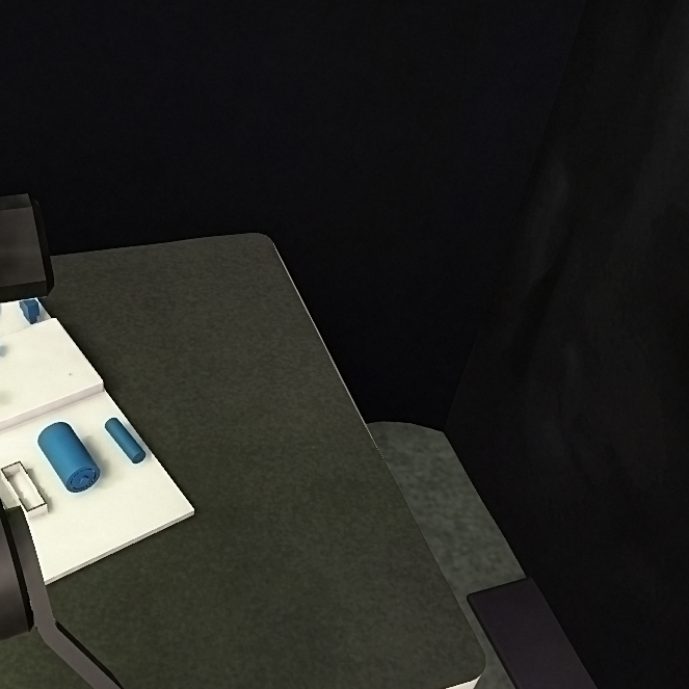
[request] Give the depth of the large blue cylinder at [70, 455] relative to the camera. Answer in mm. Return JSON.
[reply] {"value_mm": 801}
[request] quick check: the spot at [133, 523] or the spot at [6, 305] closer to cam? Return JSON.
[reply] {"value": "spot at [133, 523]"}
[request] For this image, determine the depth of the spot at [85, 310]. Answer in mm. Return JSON.
[reply] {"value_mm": 994}
